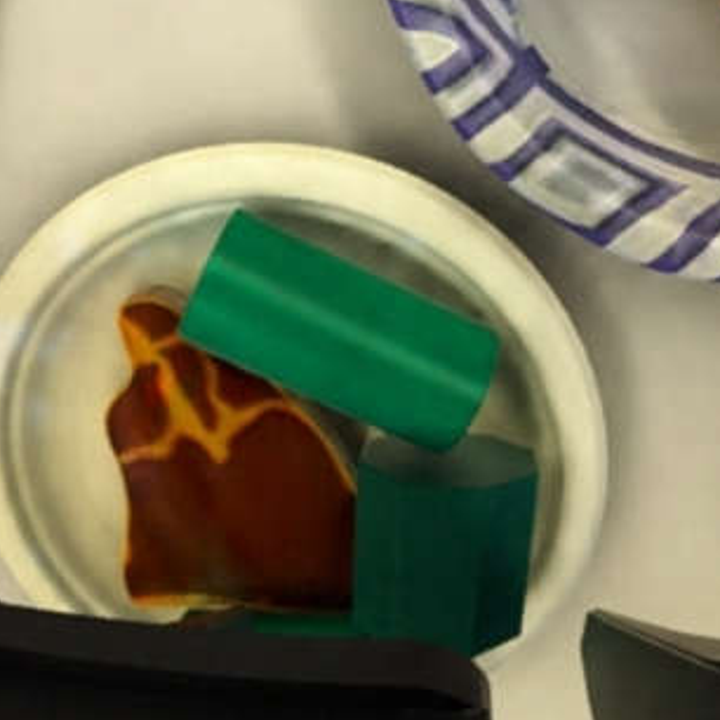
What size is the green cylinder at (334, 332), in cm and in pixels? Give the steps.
Real size ≈ 5.9 cm
Edges: (202, 269), (482, 402)
Apparent size = √((482 − 202)² + (402 − 269)²) = 310 px
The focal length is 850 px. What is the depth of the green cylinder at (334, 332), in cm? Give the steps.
Distance from the camera = focal length × real size ÷ apparent size = 850 × 5.9 ÷ 310 = 16.2 cm
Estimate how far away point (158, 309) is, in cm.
17.9
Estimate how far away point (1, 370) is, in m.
0.18
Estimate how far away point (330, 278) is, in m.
0.16
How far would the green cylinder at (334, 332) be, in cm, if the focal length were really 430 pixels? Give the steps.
Distance from the camera = focal length × real size ÷ apparent size = 430 × 5.9 ÷ 310 = 8.2 cm
